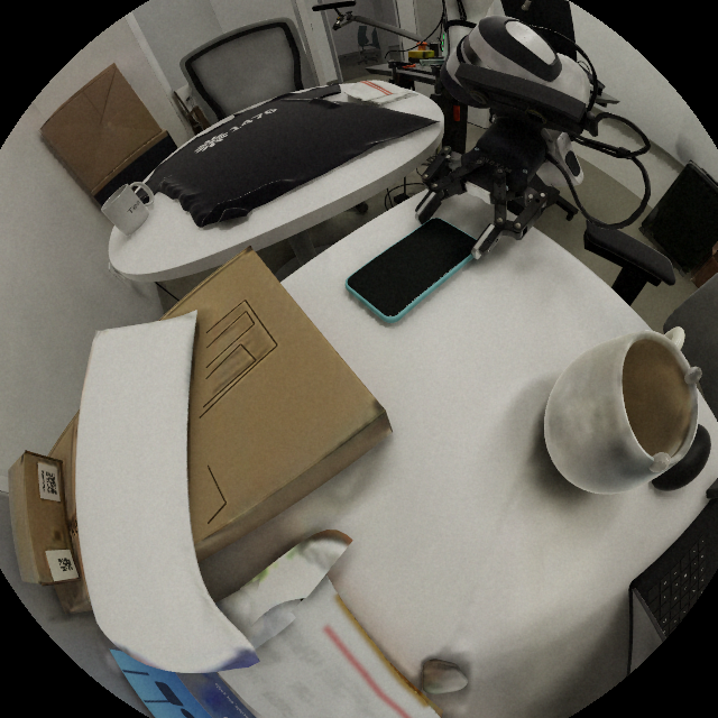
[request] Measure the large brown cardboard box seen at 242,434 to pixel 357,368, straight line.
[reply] 12.0 cm
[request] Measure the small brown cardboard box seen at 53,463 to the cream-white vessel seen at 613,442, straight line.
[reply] 46.1 cm
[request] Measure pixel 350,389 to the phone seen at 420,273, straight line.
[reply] 16.0 cm
